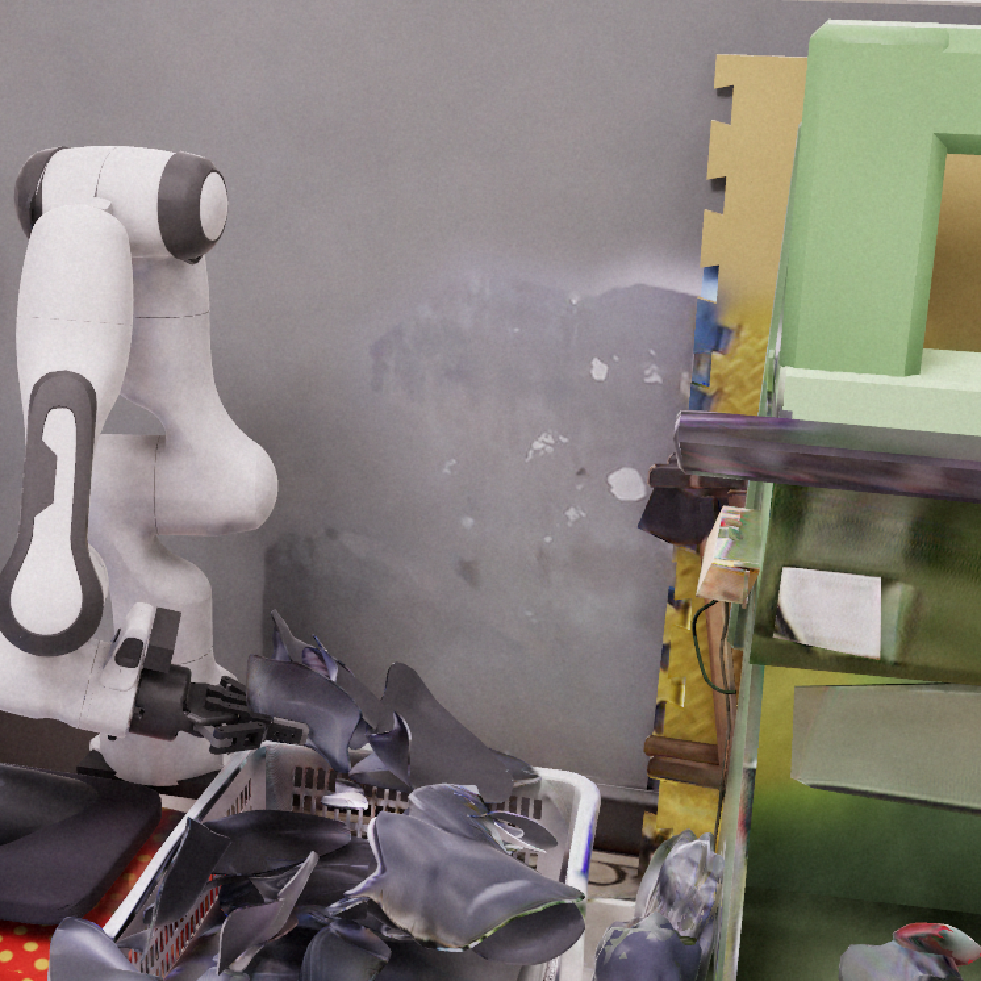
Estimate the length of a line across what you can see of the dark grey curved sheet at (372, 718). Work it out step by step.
True size ~ 30.5 cm
Opposite edges: (247, 665), (512, 777)
Size in the image = sqrt((512 - 247)**2 + (777 - 665)**2) = 288 px
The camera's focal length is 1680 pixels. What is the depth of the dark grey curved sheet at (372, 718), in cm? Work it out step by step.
Depth = focal length * true size / size in the image = 1680 * 30.5 / 288 = 177.9 cm
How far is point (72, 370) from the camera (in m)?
1.565
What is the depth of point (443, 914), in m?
1.406
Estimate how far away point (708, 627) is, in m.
1.951
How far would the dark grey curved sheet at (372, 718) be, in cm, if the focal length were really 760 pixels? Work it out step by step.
Depth = focal length * true size / size in the image = 760 * 30.5 / 288 = 80.5 cm
